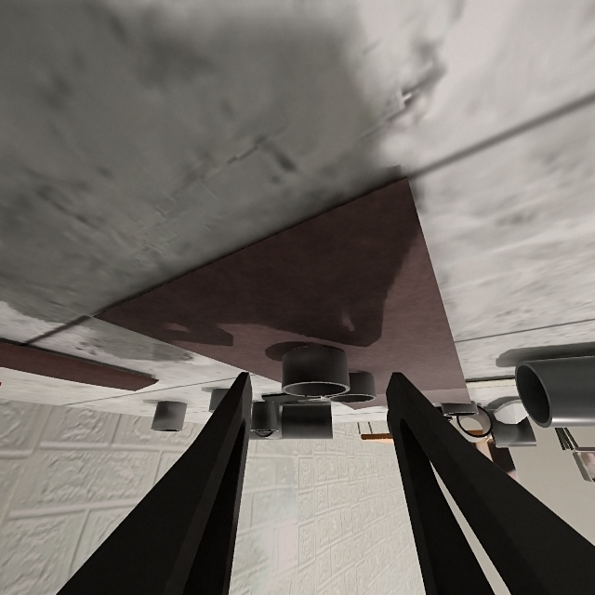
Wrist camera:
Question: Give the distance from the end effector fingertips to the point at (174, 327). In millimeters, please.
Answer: 58

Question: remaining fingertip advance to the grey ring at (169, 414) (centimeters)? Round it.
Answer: 6

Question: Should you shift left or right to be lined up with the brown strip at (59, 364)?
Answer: left

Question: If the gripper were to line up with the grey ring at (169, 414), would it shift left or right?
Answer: left

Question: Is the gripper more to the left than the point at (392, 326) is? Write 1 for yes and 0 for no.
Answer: 1

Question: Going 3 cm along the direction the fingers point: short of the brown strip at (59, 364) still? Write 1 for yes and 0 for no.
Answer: 0

